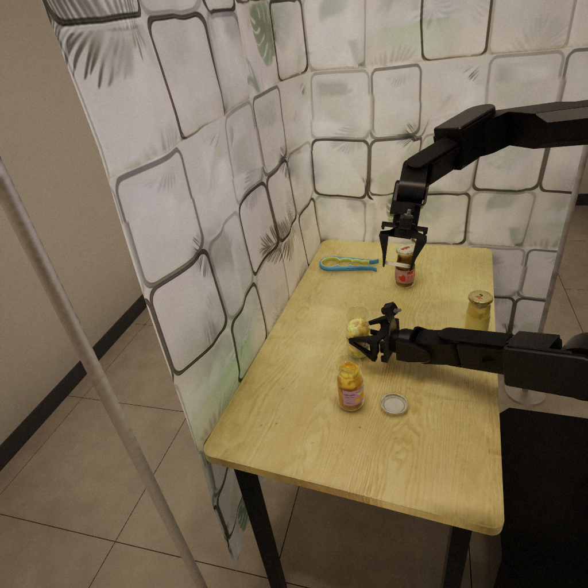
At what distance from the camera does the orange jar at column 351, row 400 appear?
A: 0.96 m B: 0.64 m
A
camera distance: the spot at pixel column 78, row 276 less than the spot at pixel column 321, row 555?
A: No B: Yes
A
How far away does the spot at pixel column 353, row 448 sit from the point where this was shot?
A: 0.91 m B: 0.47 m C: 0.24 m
A
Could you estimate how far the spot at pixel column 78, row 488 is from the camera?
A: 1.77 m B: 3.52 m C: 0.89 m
A
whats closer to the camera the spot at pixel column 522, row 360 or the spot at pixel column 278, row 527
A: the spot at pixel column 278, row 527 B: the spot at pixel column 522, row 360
B
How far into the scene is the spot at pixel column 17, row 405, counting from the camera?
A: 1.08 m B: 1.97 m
B
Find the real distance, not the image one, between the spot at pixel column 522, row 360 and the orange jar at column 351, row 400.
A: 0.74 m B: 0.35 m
B
